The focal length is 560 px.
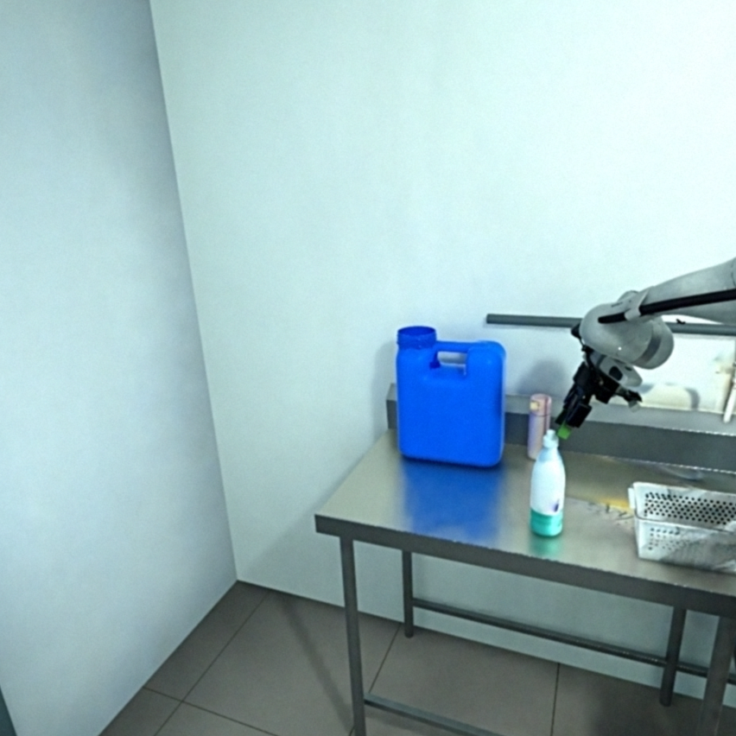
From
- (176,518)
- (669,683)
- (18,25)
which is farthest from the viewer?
(176,518)

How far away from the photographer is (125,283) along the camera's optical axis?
1.872m

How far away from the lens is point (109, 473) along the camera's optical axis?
1.871 metres

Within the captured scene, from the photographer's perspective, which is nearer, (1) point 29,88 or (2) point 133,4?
(1) point 29,88

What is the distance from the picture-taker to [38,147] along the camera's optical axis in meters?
1.552

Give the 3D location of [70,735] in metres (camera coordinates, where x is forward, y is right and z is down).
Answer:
(1.807, -0.953, 1.179)

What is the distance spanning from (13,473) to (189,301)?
872 mm

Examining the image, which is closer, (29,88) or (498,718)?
(29,88)

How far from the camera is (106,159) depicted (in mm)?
1763

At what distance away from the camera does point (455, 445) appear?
5.577 feet

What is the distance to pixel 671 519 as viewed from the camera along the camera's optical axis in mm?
1363

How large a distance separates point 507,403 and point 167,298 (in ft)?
4.138

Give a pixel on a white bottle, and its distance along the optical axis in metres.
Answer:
[549,492], 1.330 metres

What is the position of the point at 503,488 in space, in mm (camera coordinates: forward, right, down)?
(1592, 384, 342)

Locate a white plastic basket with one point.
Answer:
(667, 523)

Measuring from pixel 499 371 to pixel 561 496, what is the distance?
40.4 cm

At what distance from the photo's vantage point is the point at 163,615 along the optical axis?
2.174 metres

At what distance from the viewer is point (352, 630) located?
1647 millimetres

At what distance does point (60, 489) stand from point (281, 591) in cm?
118.2

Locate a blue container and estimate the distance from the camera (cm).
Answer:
(455, 398), 165.1 cm
